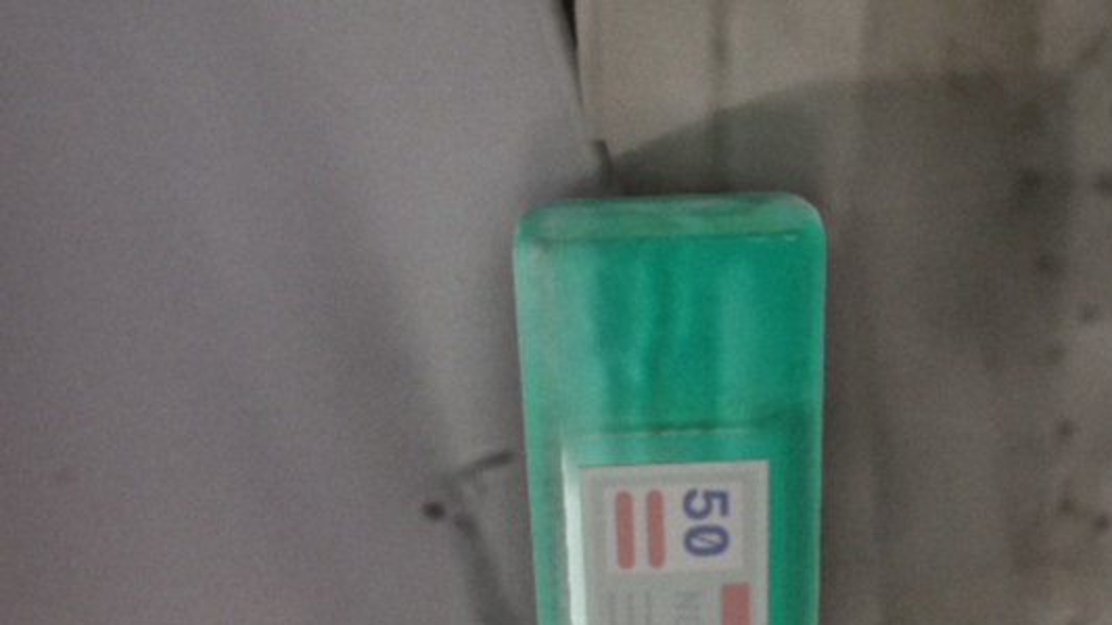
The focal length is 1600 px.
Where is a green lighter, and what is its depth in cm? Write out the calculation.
Position in the image: (674, 557)
Opposite edges: (526, 472), (821, 472)
Apparent size = 821 - 526 = 295 px
True size: about 2.5 cm
Depth = focal length * true size / apparent size = 1600 * 2.5 / 295 = 13.6 cm
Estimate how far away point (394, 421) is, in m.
0.14
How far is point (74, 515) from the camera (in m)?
0.14
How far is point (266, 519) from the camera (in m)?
0.15
